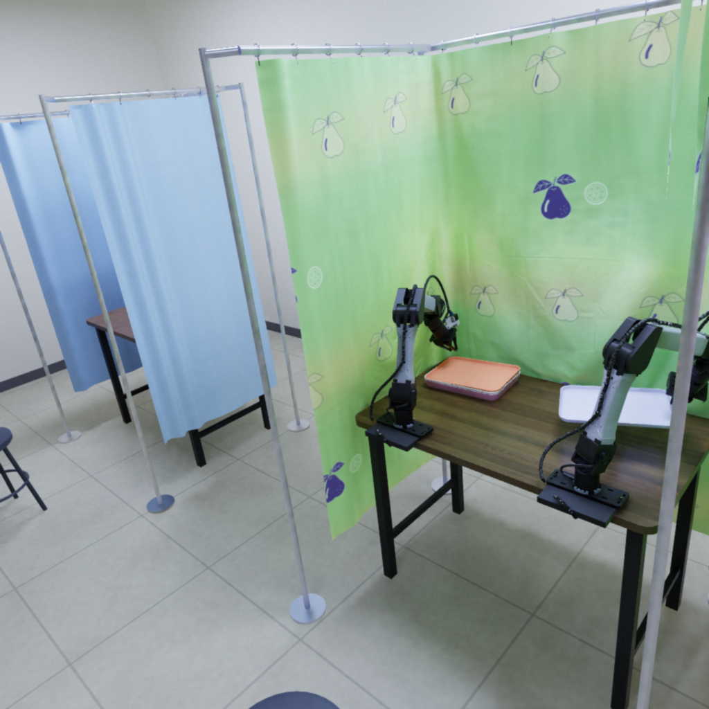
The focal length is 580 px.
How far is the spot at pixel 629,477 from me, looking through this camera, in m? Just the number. 1.58
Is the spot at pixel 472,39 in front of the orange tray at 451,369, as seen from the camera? Yes.
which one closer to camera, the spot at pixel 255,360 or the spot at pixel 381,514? spot at pixel 381,514
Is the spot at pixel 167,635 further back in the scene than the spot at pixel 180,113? No.
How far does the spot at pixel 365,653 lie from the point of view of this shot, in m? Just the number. 2.01
